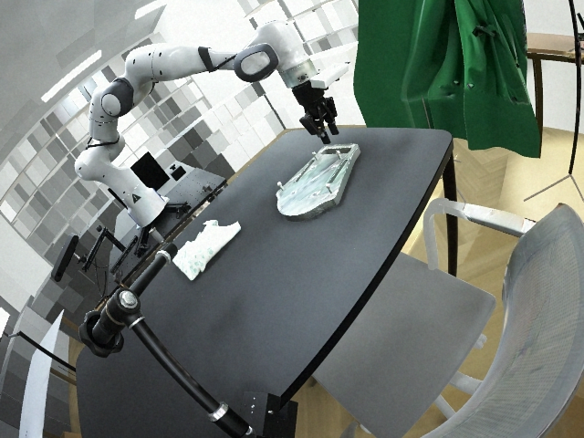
The z-distance from the camera to the spot at column 286, row 187 is 68.4 centimeters.
The z-distance from the camera to the translucent plate near column 318, row 177 is 64.5 centimeters.
The z-distance from the camera to the spot at column 190, row 59 is 55.5 centimeters.
